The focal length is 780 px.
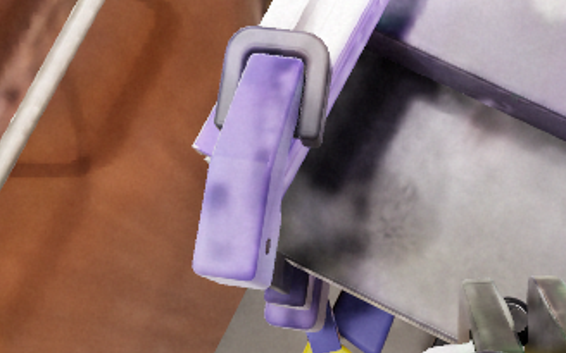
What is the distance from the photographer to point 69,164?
0.41 meters

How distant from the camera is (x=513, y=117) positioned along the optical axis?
10.43 inches

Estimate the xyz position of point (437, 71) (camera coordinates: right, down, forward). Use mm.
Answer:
(51, -35, 261)

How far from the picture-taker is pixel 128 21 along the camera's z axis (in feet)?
1.31

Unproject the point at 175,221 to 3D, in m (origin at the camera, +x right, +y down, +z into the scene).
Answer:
(-0.081, 0.035, 0.605)

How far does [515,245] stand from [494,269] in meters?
0.01

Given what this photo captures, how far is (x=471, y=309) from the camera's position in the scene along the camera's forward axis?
150 millimetres

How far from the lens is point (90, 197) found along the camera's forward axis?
1.466 feet

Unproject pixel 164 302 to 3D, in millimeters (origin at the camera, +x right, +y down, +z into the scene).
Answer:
(-100, 108, 676)

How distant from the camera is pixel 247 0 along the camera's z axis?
0.54 meters

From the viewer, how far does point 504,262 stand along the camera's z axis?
25.5 cm

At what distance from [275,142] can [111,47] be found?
22.5cm

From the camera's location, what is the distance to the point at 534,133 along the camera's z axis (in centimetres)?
26.3

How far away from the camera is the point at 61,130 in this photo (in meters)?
0.39
